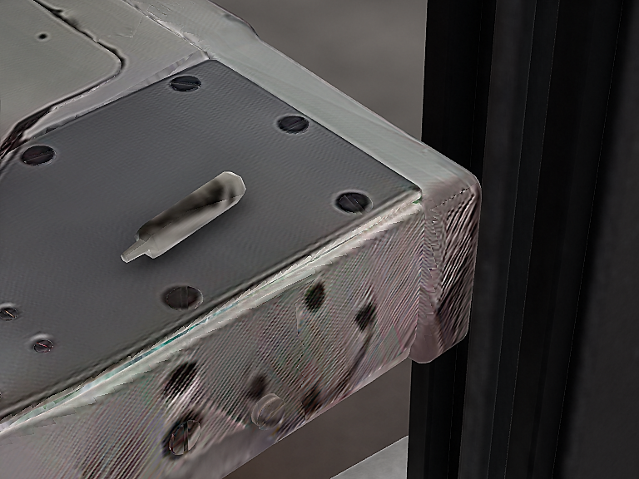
Operator: Is the gap between the camera and the point at [310, 127] smaller than 21 inches?
1. No 2. Yes
Robot: 2
Operator: Has the point at [258, 167] got more than 6.4 inches of space between it and the camera?
1. Yes 2. No
Robot: 1
Operator: Which sits in front relative to the camera, the point at [420, 367] or the point at [546, 131]?
1. the point at [420, 367] 2. the point at [546, 131]
Robot: 2
